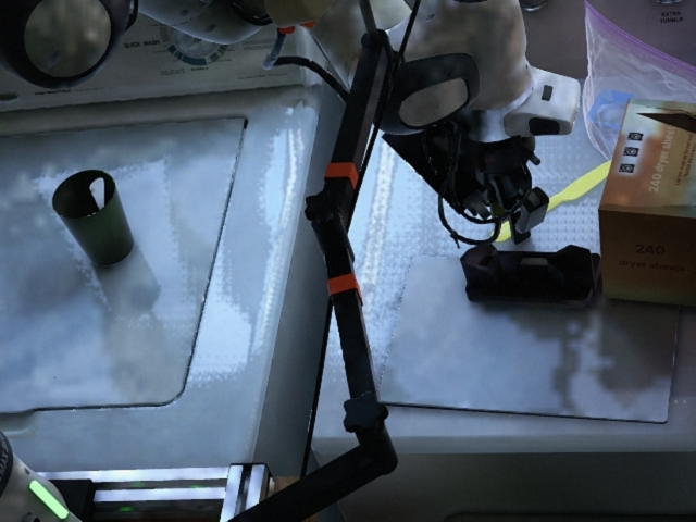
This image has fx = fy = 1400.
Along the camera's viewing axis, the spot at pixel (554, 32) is 1.67 meters out.
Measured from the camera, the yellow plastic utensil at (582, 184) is 1.58 meters away.
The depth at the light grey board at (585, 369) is 1.42 meters.
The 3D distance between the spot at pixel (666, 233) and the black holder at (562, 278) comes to 0.13 meters.
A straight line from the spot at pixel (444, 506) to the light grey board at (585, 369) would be 0.23 meters long.
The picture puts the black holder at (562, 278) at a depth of 1.46 meters.
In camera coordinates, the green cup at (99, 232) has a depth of 1.61 meters.
